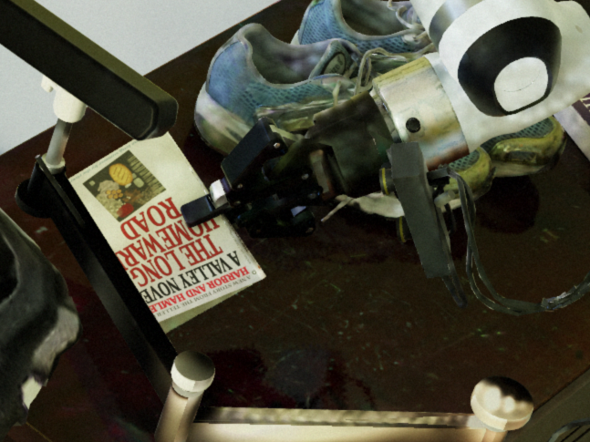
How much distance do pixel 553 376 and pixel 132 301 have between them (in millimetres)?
600

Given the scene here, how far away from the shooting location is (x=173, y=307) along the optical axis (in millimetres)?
2433

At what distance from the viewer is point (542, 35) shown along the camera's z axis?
2.385 metres

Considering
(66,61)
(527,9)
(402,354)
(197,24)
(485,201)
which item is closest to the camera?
(66,61)

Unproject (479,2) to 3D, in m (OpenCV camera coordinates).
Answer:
(0.141, -0.168, 2.384)

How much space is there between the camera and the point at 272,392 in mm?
2499

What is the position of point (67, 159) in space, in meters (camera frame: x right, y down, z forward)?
(-0.194, -0.053, 2.655)

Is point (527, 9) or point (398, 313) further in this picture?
point (398, 313)

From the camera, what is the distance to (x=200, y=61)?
280.5 cm

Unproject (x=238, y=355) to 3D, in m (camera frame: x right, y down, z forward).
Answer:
(-0.046, 0.109, 2.522)

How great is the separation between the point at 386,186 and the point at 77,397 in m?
0.294

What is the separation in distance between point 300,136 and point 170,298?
167 mm

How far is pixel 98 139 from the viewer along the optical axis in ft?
8.808

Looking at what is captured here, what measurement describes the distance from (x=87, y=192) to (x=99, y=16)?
106.4cm

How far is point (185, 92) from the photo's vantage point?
9.073 ft

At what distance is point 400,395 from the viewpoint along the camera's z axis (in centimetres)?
253.5

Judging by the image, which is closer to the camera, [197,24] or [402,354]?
[402,354]

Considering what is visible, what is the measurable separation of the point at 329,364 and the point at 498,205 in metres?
0.293

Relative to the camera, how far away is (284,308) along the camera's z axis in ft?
8.464

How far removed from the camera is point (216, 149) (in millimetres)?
2700

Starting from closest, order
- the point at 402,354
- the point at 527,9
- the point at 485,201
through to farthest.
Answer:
the point at 527,9
the point at 402,354
the point at 485,201

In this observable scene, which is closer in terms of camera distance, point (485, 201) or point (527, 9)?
point (527, 9)

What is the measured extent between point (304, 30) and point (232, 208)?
13.18 inches
